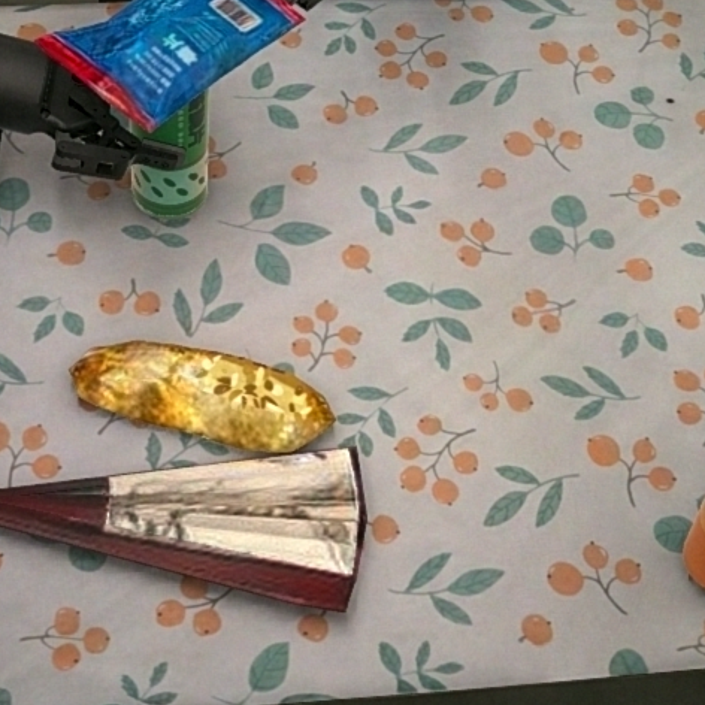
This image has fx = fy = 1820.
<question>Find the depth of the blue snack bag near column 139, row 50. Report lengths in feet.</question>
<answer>4.6</answer>
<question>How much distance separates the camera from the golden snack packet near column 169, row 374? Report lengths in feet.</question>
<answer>4.7</answer>
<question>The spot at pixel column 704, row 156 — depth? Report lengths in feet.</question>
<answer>5.4</answer>
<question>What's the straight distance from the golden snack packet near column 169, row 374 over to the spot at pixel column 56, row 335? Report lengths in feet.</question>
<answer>0.4</answer>
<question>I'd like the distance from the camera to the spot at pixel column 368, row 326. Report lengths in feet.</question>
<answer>5.0</answer>
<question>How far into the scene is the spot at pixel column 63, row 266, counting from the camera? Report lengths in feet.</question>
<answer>5.0</answer>
